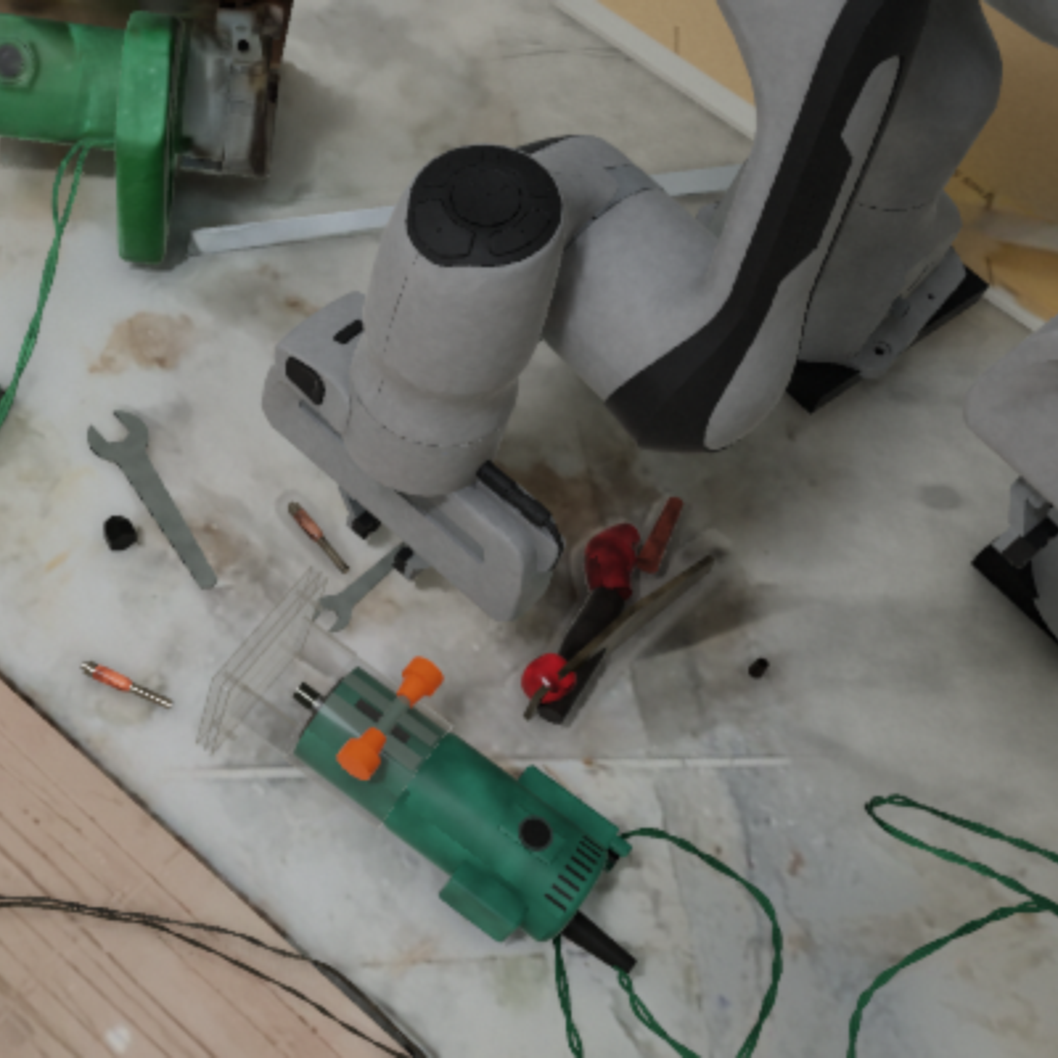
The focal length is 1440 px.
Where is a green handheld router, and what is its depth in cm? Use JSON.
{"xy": [498, 887], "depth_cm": 75.9}
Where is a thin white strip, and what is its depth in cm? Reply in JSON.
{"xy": [374, 226], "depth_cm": 107.1}
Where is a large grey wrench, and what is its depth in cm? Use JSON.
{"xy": [115, 450], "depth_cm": 93.2}
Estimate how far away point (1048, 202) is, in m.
1.19
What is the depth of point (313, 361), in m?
0.77
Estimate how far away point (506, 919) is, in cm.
75.2
